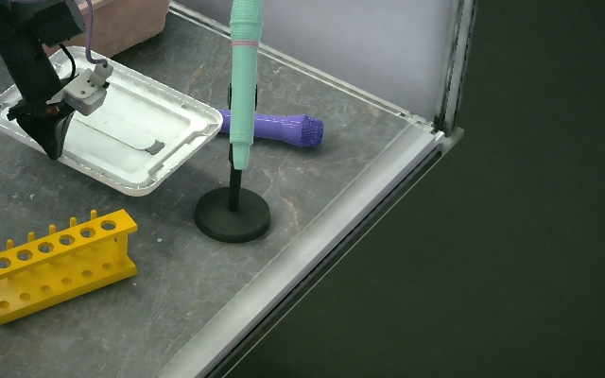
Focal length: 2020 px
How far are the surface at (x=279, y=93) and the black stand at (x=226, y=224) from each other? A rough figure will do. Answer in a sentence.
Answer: That's roughly 0.3 m.
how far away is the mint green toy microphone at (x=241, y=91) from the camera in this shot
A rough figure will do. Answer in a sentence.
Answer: It's about 2.7 m away.
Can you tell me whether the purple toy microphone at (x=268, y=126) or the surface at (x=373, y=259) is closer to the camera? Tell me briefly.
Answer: The purple toy microphone at (x=268, y=126), I think.
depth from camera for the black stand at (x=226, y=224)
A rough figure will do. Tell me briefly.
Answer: Somewhere near 2.9 m.
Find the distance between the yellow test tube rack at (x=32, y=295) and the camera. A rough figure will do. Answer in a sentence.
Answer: It's roughly 2.8 m from the lens.
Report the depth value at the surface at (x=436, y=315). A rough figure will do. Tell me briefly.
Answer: Looks like 3.9 m.
